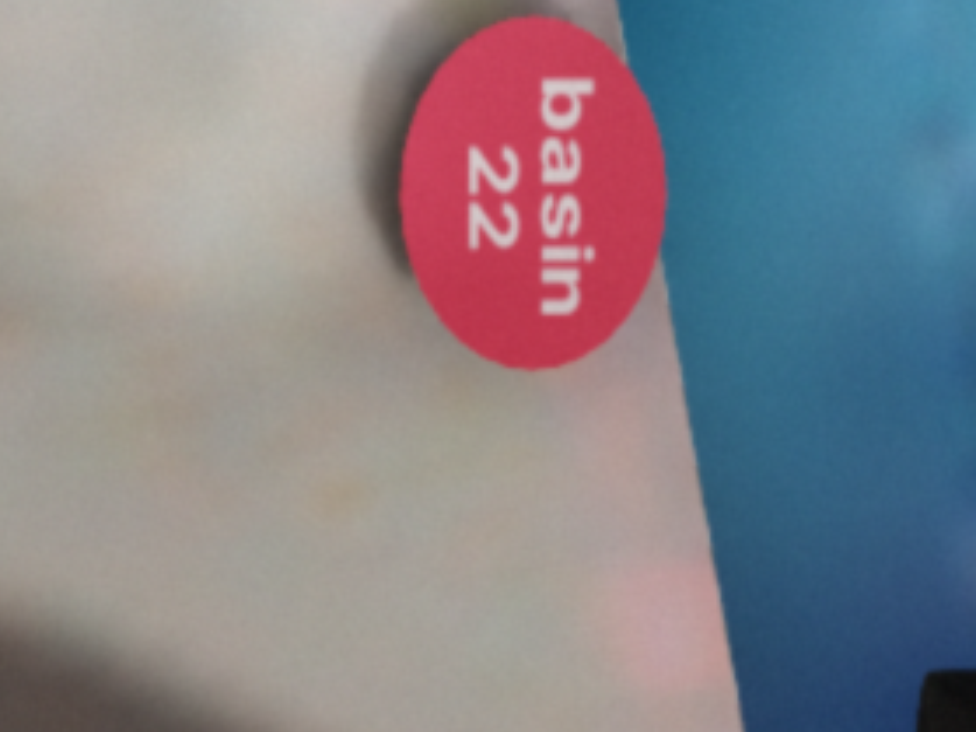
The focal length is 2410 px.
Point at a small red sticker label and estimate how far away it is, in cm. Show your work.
Position in the image: (488, 152)
Edges: (531, 17), (531, 371)
Span in pixels = 371 - 17 = 354 px
Physical span ~ 2.5 cm
Depth = focal length * physical span / span in pixels = 2410 * 2.5 / 354 = 17.0 cm
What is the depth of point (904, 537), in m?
0.429
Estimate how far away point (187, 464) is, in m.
0.179
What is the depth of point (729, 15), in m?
0.395
